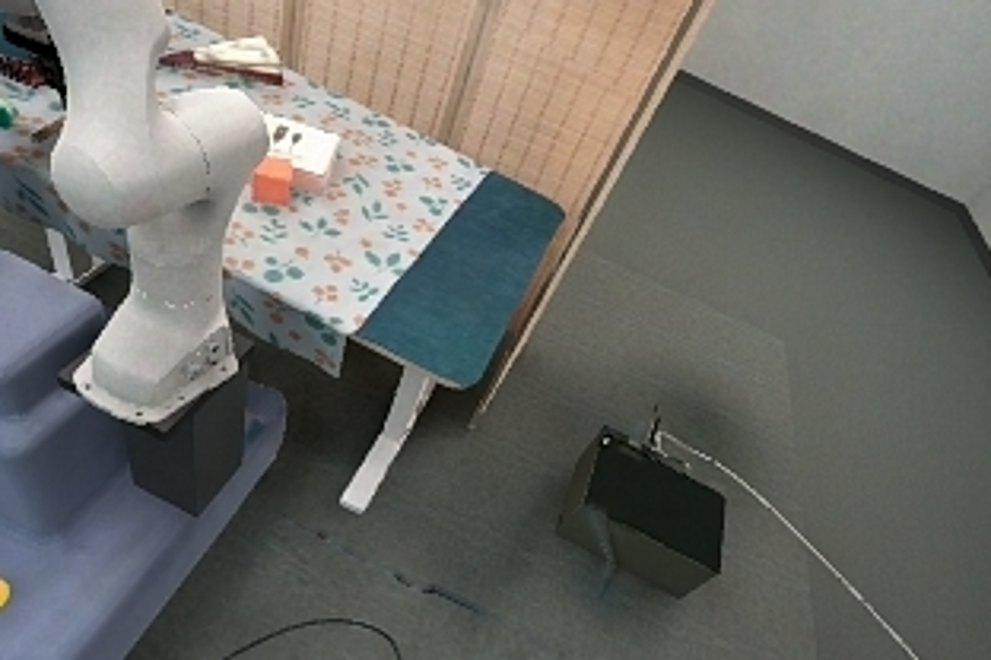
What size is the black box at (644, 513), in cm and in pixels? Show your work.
True size ≈ 46.9 cm
Edge pixels: (571, 475), (720, 552)
Size in the image = √((720 - 571)² + (552 - 475)²) = 168 px
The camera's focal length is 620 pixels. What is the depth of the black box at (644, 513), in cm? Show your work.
Depth = focal length · true size / size in the image = 620 · 46.9 / 168 = 173.1 cm
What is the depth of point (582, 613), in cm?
169.7
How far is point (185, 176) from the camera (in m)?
0.669
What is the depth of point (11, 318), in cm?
89.0
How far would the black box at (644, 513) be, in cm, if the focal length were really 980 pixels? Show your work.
Depth = focal length · true size / size in the image = 980 · 46.9 / 168 = 273.6 cm
